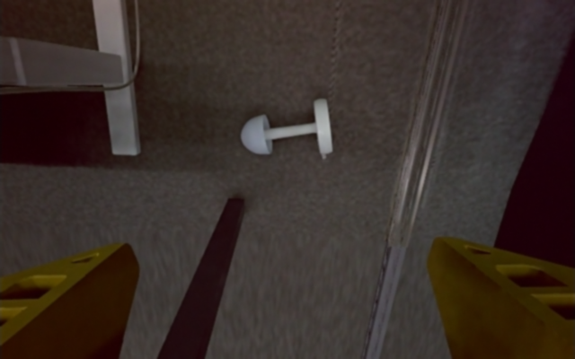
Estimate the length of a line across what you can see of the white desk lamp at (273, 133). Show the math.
Physical size ≈ 19.7 cm
Edges: (241, 137), (330, 127)
Apparent size = √((330 - 241)² + (137 - 127)²) = 90 px
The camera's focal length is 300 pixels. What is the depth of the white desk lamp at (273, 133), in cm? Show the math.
Depth = focal length · physical size / apparent size = 300 · 19.7 / 90 = 65.7 cm
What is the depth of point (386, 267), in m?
0.805
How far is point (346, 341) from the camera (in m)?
0.926
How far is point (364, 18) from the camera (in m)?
0.646
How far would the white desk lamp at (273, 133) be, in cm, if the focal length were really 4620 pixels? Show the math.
Depth = focal length · physical size / apparent size = 4620 · 19.7 / 90 = 1011.3 cm
